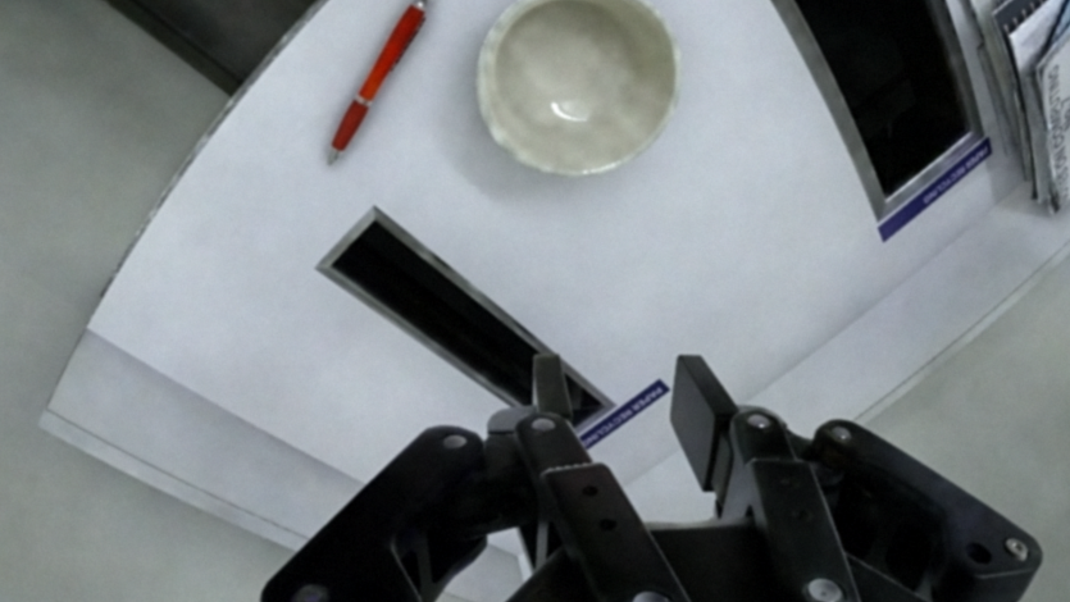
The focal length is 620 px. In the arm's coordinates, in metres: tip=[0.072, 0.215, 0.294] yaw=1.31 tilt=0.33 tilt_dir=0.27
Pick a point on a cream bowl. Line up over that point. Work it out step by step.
Cream bowl: at (597, 40)
Going straight down, the gripper lands at: (485, 117)
Error right in the image ≈ 0.085 m
Error up in the image ≈ 0.037 m
Image right, in the arm's axes = (cos(yaw), sin(yaw)) = (cos(1.31), sin(1.31)) = (0.258, 0.966)
Image up, in the arm's axes = (-sin(yaw), cos(yaw)) = (-0.966, 0.258)
Move = error right · image right + error up · image up = 0.085 · (0.258, 0.966) + 0.037 · (-0.966, 0.258) = (-0.014, 0.092) m
New position = tip + move = (0.072, 0.215) + (-0.014, 0.092) = (0.058, 0.307) m
Length of the move = √((-0.014)² + 0.092²) = 0.093 m
Lined up before the move (within 0.02 m)? 0.093 ≥ 0.02, so no
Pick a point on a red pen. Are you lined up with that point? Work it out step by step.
Red pen: at (390, 53)
Going straight down, the gripper lands at: (485, 117)
Error right in the image ≈ -0.053 m
Error up in the image ≈ 0.036 m
Image right, in the arm's axes = (cos(yaw), sin(yaw)) = (cos(1.31), sin(1.31)) = (0.258, 0.966)
Image up, in the arm's axes = (-sin(yaw), cos(yaw)) = (-0.966, 0.258)
Move = error right · image right + error up · image up = -0.053 · (0.258, 0.966) + 0.036 · (-0.966, 0.258) = (-0.048, -0.042) m
New position = tip + move = (0.072, 0.215) + (-0.048, -0.042) = (0.024, 0.173) m
Length of the move = √((-0.048)² + (-0.042)²) = 0.064 m
Lined up (within 0.02 m)? 0.064 ≥ 0.02, so no
